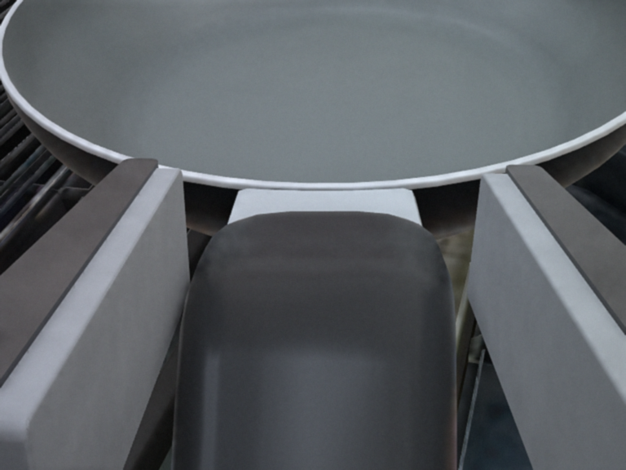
Question: From the camera's point of view, how much farther is the surface at (580, 150) than the surface at (249, 232)?
1: 6.1cm
2: 2.1cm
3: 3.6cm
4: 1.2cm
Answer: 3

Question: From the camera's point of view, how much farther is the surface at (618, 147) than the surface at (258, 277)?
1: 6.6cm
2: 11.5cm
3: 19.9cm
4: 3.8cm
Answer: 1

Question: From the camera's point of view, how much farther is the surface at (494, 77) than the surface at (70, 249)?
1: 16.4cm
2: 34.0cm
3: 70.2cm
4: 8.0cm
Answer: 1

Question: What's the z-distance of the surface at (125, 351) from the camera?
1: 6.1cm
2: 2.8cm
Answer: 1

Question: How far would I have to move to get from the surface at (70, 249) to the surface at (494, 77) in a straight line?
1: 19.2cm
2: 33.5cm
3: 10.9cm
4: 58.7cm
Answer: 1

